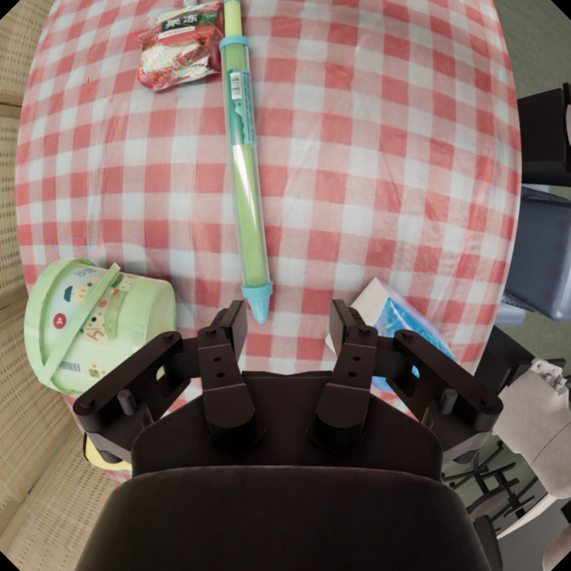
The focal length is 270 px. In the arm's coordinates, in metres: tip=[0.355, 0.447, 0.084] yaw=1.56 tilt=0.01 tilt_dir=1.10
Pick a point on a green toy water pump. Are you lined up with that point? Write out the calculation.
Green toy water pump: pixel (235, 44)
Going straight down, the gripper lands at: (287, 262)
Offset right in the picture: about -0.045 m
Offset up in the picture: about 0.227 m
Picture right, in the arm's axes = (cos(yaw), sin(yaw)) = (cos(1.56), sin(1.56)) = (0.011, 1.000)
Picture up, in the arm's axes = (-sin(yaw), cos(yaw)) = (-1.000, 0.011)
Move = offset right * picture right + offset up * picture up = -0.045 * (0.011, 1.000) + 0.227 * (-1.000, 0.011) = (-0.227, -0.043) m
New position = tip + move = (0.355, 0.447) + (-0.227, -0.043) = (0.128, 0.404) m
Distance to move = sqrt((-0.227)^2 + (-0.043)^2) = 0.231 m
Lined up (within 0.02 m)? 0.231 >= 0.02, so no
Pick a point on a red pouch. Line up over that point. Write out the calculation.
Red pouch: pixel (169, 57)
Going straight down, the gripper lands at: (287, 262)
Offset right in the picture: about -0.110 m
Offset up in the picture: about 0.221 m
Picture right, in the arm's axes = (cos(yaw), sin(yaw)) = (cos(1.56), sin(1.56)) = (0.011, 1.000)
Picture up, in the arm's axes = (-sin(yaw), cos(yaw)) = (-1.000, 0.011)
Move = offset right * picture right + offset up * picture up = -0.110 * (0.011, 1.000) + 0.221 * (-1.000, 0.011) = (-0.222, -0.108) m
New position = tip + move = (0.355, 0.447) + (-0.222, -0.108) = (0.133, 0.339) m
Distance to move = sqrt((-0.222)^2 + (-0.108)^2) = 0.247 m
Lined up before moving (within 0.02 m)? 0.247 >= 0.02, so no
